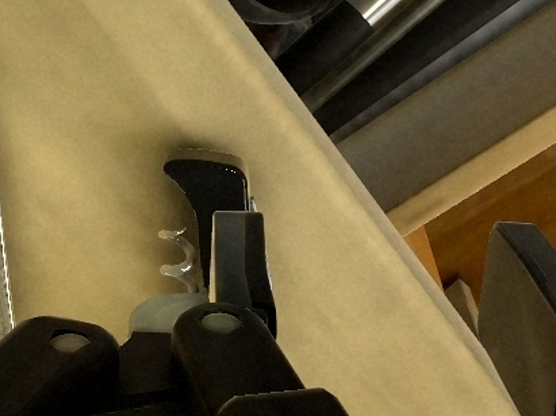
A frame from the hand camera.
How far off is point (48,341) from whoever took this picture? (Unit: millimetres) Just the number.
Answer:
117
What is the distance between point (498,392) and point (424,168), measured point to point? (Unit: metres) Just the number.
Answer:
0.110
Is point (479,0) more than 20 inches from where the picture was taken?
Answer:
No
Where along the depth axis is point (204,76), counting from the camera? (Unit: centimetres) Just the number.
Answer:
22.7
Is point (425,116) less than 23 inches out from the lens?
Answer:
Yes
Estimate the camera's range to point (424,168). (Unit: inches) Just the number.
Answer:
14.0
